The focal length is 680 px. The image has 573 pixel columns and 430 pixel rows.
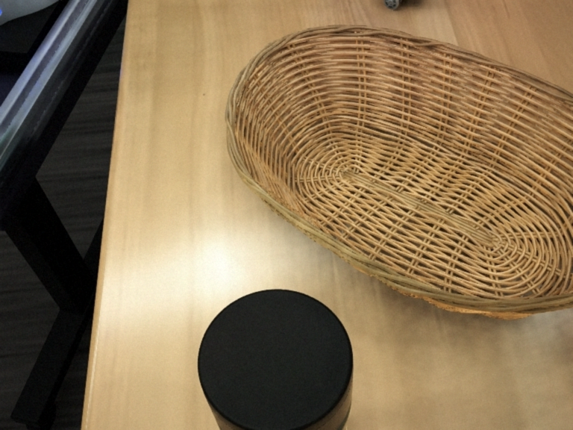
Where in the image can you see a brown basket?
(262,181)

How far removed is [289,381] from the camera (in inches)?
7.79

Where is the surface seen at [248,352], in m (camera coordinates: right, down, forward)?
(-0.012, 0.042, 0.204)

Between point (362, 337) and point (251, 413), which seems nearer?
point (251, 413)

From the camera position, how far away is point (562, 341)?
332 mm

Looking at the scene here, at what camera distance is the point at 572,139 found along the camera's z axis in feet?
1.163

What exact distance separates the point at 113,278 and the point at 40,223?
0.887 meters

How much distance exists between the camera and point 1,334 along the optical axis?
4.876ft

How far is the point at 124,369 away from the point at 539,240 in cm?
22.6

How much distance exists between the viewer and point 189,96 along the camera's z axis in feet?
1.484

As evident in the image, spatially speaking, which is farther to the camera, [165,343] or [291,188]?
[291,188]

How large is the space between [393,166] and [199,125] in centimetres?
12.9

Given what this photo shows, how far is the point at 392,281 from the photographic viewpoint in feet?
0.974

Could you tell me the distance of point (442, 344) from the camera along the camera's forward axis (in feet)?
1.101

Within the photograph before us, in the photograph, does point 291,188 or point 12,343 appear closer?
point 291,188

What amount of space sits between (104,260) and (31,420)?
1037 millimetres

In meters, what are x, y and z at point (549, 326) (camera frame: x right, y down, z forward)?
(0.131, 0.056, 0.338)

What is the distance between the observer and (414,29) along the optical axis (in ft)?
1.565
